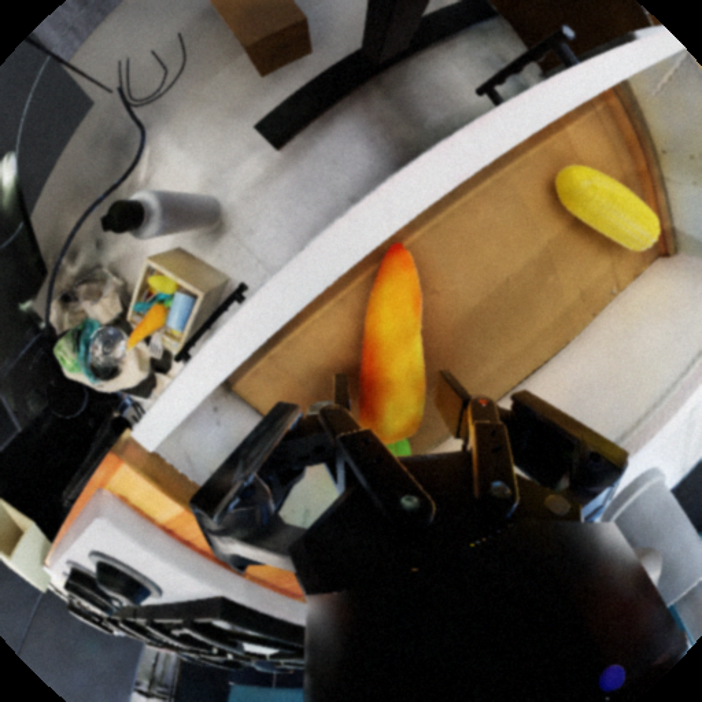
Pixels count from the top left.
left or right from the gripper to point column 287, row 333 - Left
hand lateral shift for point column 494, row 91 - Right: 170 millimetres
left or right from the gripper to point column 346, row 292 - Left
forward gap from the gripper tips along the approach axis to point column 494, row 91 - 205 millimetres
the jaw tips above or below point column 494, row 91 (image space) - Below
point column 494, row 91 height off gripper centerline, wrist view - Up: 304 millimetres
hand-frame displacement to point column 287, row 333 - Left: 57 millimetres, up: 28 millimetres, forward: 8 millimetres
